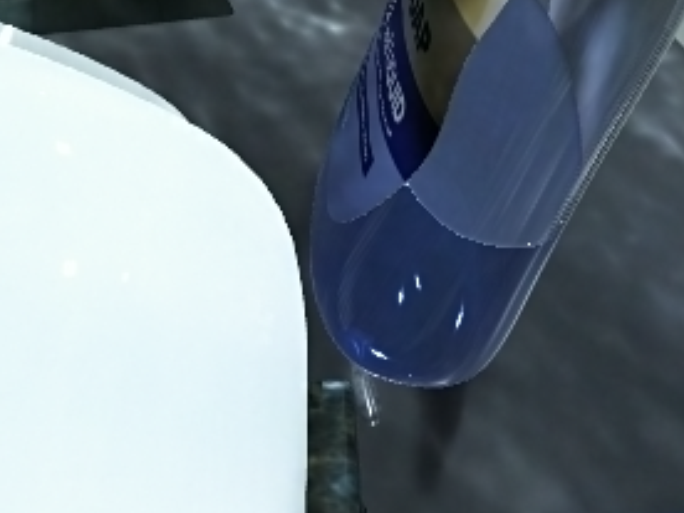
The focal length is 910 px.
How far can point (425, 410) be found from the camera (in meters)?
0.237

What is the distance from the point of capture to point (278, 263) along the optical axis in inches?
4.05

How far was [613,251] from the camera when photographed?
288mm

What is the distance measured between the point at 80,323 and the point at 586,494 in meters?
0.185

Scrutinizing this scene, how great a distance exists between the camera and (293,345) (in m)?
0.104

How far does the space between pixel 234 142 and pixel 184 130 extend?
0.186 m

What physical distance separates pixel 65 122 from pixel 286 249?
3.5 cm

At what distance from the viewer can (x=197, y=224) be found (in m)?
0.088

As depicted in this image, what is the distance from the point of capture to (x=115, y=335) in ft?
0.255

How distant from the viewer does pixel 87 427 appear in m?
0.075

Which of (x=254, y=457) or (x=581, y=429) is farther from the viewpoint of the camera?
(x=581, y=429)

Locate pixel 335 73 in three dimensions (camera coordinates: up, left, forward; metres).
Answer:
(0.063, 0.002, 0.311)

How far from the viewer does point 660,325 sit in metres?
0.273

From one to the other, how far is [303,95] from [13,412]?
0.784ft

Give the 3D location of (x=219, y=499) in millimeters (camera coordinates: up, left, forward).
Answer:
(-22, 11, 85)

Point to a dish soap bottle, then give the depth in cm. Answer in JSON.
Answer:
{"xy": [494, 43], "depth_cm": 15.4}

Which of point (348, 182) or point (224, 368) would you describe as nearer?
point (224, 368)

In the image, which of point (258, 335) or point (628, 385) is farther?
point (628, 385)
